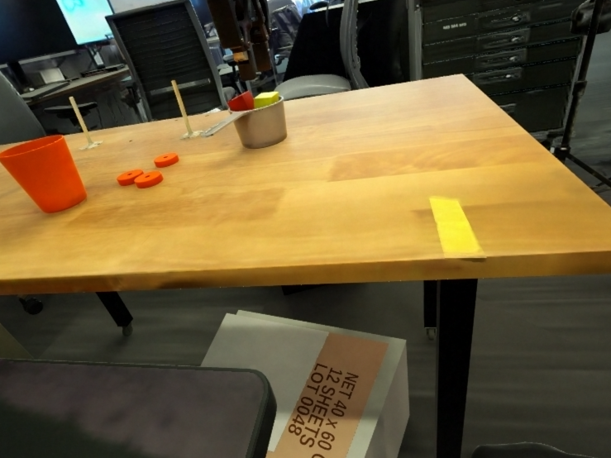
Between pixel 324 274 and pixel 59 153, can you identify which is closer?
pixel 324 274

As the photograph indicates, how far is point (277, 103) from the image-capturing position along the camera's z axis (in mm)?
522

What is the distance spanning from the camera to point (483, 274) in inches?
10.11

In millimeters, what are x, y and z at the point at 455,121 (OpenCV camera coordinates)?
(207, -149, 492)

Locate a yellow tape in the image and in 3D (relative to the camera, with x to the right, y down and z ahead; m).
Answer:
(467, 243), at (0.120, 0.011, 0.263)

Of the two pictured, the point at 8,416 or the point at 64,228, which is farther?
the point at 64,228

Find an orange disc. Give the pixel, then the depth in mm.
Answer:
(155, 178), 491 mm

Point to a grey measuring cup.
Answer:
(250, 131)

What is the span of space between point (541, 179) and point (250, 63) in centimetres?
37.7

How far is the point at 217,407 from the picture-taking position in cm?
15.5

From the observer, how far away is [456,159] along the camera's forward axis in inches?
15.25

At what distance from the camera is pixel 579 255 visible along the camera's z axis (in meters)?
0.237

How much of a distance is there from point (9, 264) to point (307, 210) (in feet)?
1.033

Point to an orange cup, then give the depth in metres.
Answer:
(62, 178), 0.459 metres

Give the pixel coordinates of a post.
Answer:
[183,110]

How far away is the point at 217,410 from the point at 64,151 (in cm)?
44.6

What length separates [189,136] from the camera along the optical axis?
679mm

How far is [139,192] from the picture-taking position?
1.584 ft

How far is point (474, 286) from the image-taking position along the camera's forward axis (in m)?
0.406

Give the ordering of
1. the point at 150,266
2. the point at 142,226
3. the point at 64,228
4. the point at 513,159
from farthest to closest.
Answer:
1. the point at 64,228
2. the point at 142,226
3. the point at 513,159
4. the point at 150,266

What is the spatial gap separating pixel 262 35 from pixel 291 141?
0.157 meters

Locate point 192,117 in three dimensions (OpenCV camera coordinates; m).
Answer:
(-0.265, -0.260, 0.837)
